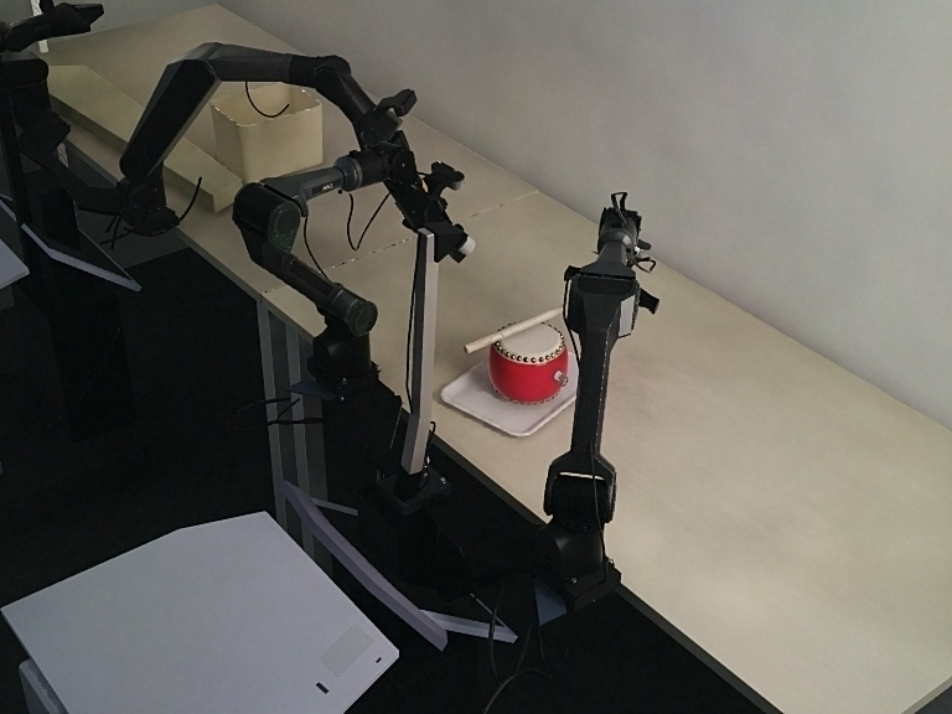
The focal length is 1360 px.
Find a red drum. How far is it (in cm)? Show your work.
Pixel: (528, 366)
Opposite edges: (492, 383), (567, 352)
Size in the image = sqrt((567 - 492)**2 + (383 - 352)**2) = 81 px
Physical size ~ 14.1 cm
Distance from the camera = focal length * physical size / size in the image = 1360 * 14.1 / 81 = 236.7 cm
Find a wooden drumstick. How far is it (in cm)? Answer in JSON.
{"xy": [507, 331], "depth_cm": 233.6}
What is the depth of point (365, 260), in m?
2.767
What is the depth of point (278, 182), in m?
2.085
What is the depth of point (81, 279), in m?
3.129
